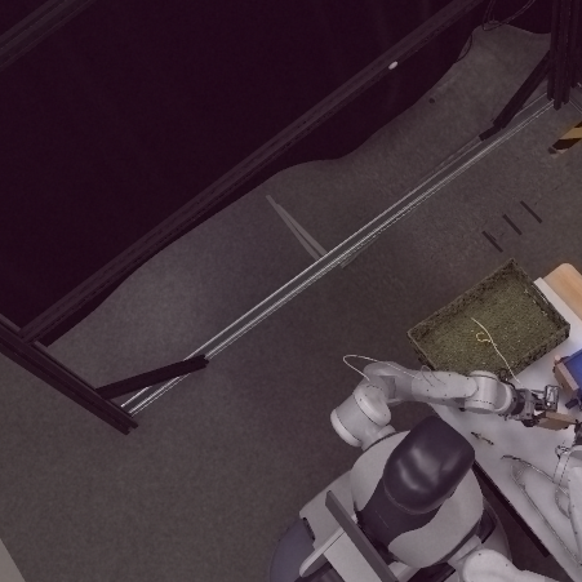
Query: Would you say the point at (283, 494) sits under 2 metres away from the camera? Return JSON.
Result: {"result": false}
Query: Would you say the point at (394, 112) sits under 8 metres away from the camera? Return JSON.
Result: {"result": true}
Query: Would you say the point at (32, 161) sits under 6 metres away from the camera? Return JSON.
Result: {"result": true}
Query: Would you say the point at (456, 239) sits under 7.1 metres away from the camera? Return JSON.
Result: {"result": true}
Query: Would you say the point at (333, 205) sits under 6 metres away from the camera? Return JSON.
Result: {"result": true}
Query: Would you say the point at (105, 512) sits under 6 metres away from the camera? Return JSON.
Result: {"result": true}
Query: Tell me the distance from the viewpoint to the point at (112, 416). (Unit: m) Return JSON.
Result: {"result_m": 3.97}
